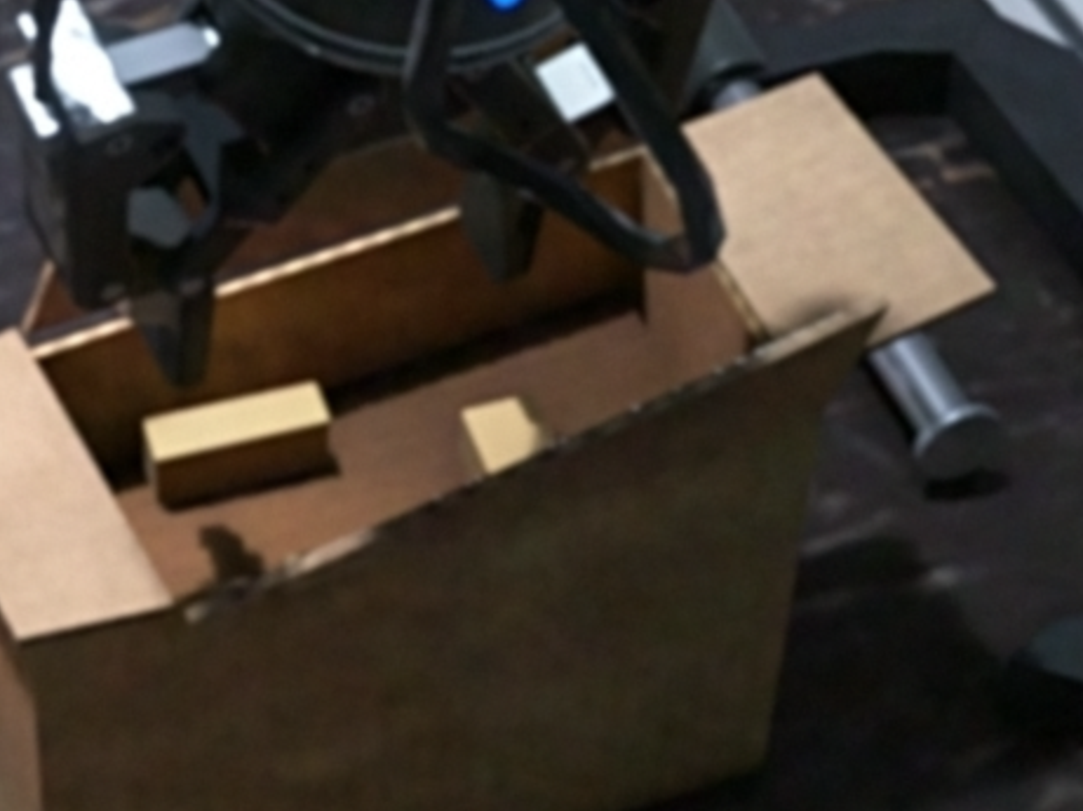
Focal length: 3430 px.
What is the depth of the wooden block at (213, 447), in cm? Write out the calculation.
Physical span ≈ 4.2 cm
Edges: (145, 463), (328, 423)
Span in pixels = √((328 - 145)² + (463 - 423)²) = 187 px
Depth = focal length · physical span / span in pixels = 3430 · 4.2 / 187 = 77.0 cm
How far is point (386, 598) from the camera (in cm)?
72.8
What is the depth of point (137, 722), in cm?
72.5
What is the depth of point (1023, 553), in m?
0.882
